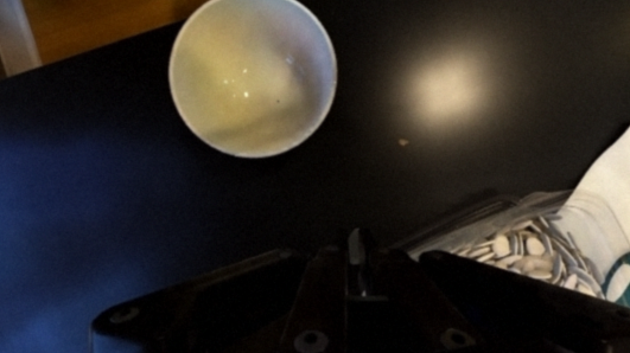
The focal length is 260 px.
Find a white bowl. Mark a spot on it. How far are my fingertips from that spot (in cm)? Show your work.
Where the fingertips would meet: at (356, 247), depth ≈ 14.7 cm
White bowl: at (271, 75), depth ≈ 23.2 cm
Ahead = object depth - fingertip depth = 23.2 - 14.7 = 8.5 cm
Right of the fingertips ≈ -7.1 cm
Down from the fingertips ≈ -12.7 cm
Total distance = sqrt(ahead^2 + right^2 + down^2) = sqrt(8.5^2 + (-7.1)^2 + (-12.7)^2) = 16.9 cm
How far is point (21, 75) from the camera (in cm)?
24.2
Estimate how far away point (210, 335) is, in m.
0.08
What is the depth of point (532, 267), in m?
0.20
